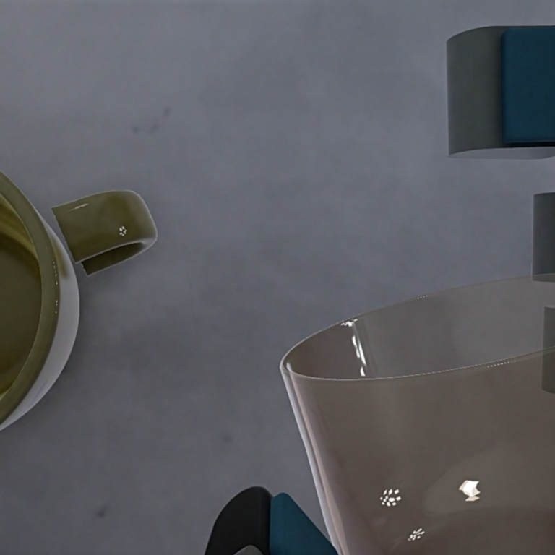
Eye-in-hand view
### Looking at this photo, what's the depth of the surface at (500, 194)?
25.5 cm

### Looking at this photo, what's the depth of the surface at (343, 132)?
23.8 cm

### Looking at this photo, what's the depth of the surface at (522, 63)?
10.4 cm

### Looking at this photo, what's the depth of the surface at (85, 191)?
20.8 cm

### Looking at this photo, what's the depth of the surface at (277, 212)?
22.6 cm

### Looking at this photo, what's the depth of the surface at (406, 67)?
25.0 cm

